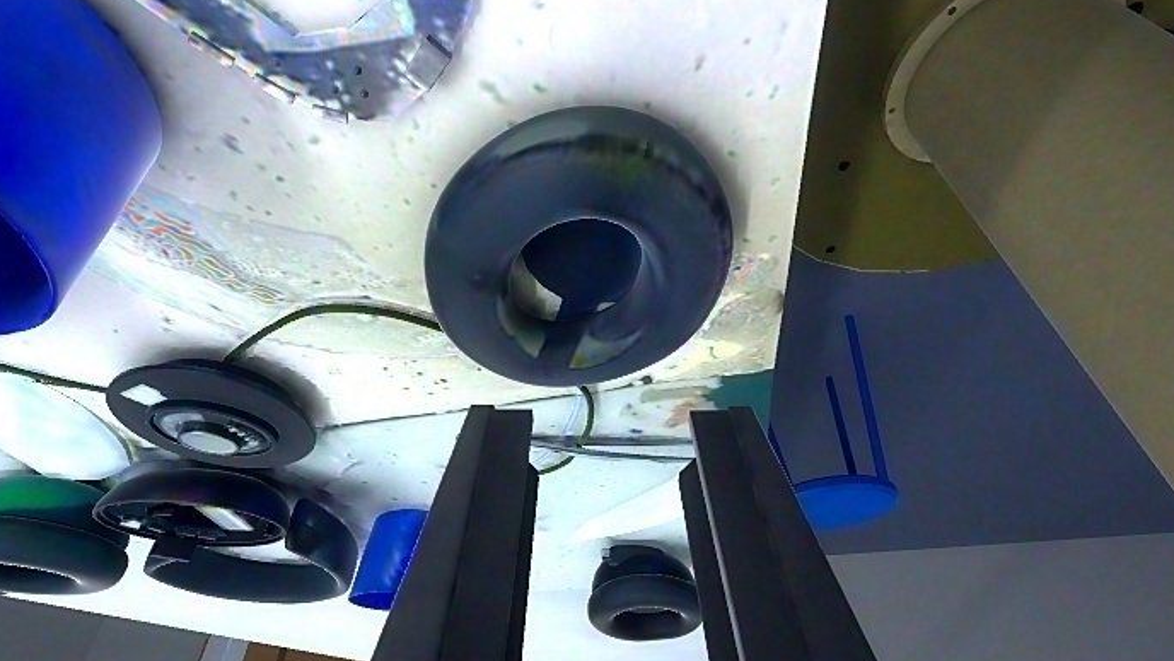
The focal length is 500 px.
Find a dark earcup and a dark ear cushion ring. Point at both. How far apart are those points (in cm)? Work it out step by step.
Dark earcup: at (11, 523), depth: about 24.0 cm
Dark ear cushion ring: at (632, 239), depth: about 14.7 cm
Difference across the image: about 31.0 cm
Depth difference = 24.0 - 14.7 = 9.3 cm
Distance = sqrt(difference across the image^2 + depth difference^2) = sqrt(31.0^2 + 9.3^2) = 32.4 cm
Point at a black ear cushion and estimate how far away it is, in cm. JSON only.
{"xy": [647, 579], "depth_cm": 36.1}
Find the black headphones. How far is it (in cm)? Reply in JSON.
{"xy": [186, 503], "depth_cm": 24.2}
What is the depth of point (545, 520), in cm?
34.8
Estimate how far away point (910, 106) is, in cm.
49.0
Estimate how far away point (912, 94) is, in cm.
48.3
